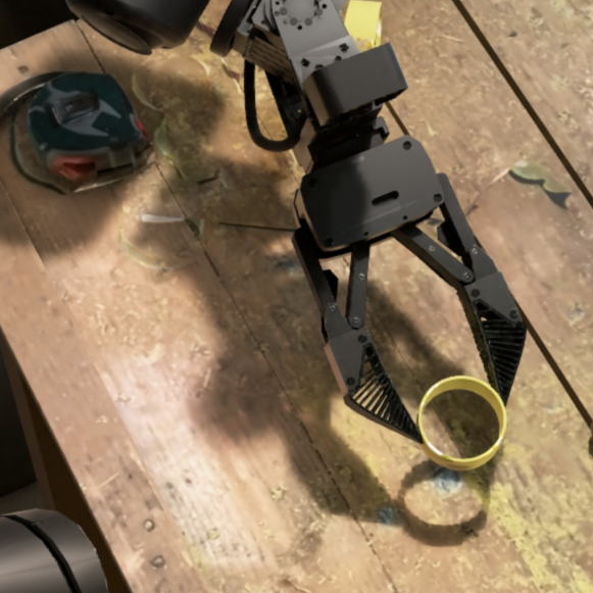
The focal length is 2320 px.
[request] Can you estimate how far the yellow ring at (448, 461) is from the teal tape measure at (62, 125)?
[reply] about 0.36 m
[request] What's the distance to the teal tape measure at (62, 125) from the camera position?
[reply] about 1.51 m
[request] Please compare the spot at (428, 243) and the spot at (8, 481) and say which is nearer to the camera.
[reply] the spot at (428, 243)
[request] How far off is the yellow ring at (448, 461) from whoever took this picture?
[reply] about 1.33 m
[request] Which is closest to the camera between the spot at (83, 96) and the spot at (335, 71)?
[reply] the spot at (335, 71)
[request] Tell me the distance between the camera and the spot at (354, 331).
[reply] about 1.34 m
